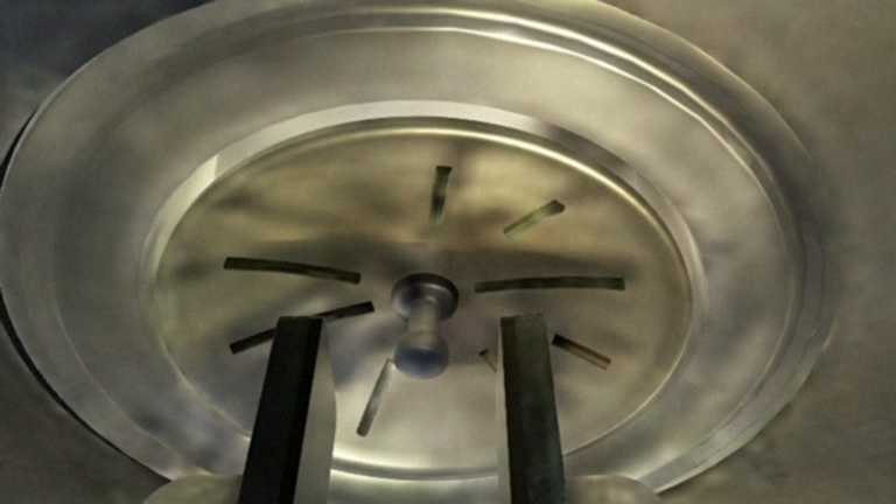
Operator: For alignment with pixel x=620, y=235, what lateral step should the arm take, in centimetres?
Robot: Around 3.0 centimetres right.
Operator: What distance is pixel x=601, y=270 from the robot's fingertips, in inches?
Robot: That's about 1.2 inches.
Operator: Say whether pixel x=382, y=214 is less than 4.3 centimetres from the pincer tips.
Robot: Yes.
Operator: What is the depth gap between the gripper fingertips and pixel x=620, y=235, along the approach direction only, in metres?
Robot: Roughly 0.006 metres.
